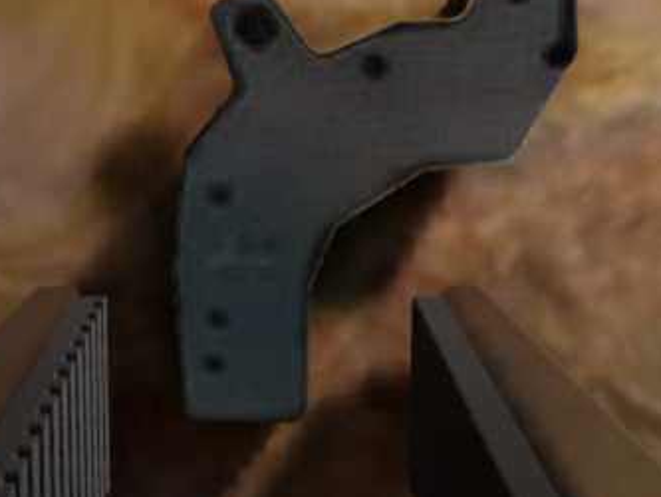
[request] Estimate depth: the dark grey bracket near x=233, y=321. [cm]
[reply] 12.1 cm
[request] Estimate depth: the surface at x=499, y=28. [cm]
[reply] 11.6 cm
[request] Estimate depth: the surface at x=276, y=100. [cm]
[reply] 11.6 cm
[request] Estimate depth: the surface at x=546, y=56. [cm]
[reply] 11.7 cm
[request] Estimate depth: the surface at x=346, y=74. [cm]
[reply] 11.6 cm
